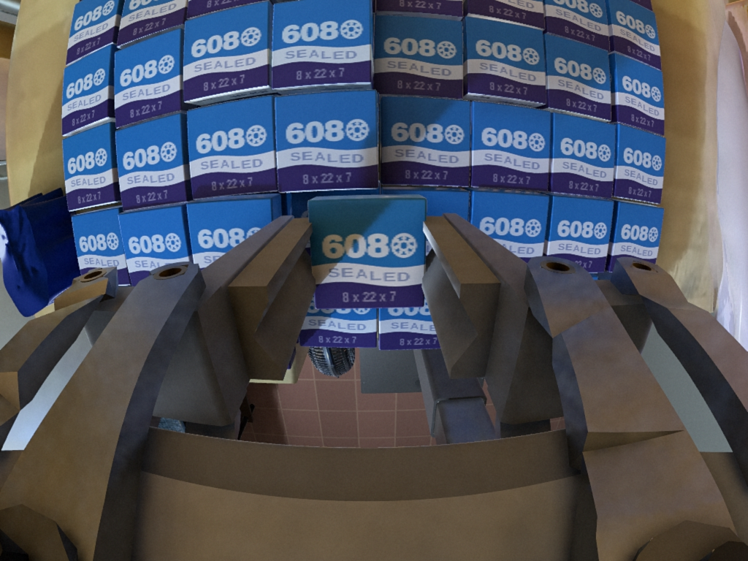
Question: Please give the three-axis offset from the jaws to the stacked blue box at (242, 166). Answer in centimeters. No need to be exact. Reply in plain English.
Answer: The displacement from the fingertips to the stacked blue box at (242, 166) in the end-effector frame is 5 centimetres to the left, 3 centimetres up and 1 centimetre forward.

Question: How far do the fingertips need to slide left or right to match up with the small blue box at (222, 59)? Answer in centimeters. No need to be exact. Reply in plain English.
Answer: Lining my fingers up with the small blue box at (222, 59) takes a sideways move of 5 centimetres to the left.

Question: For the small blue box at (222, 59), give the up-or-down offset from the gripper's boresight in the wrist image. Answer in centimeters. No need to be exact. Reply in plain English.
Answer: Relative to where the jaws point in the wrist view, the small blue box at (222, 59) is 7 centimetres up.

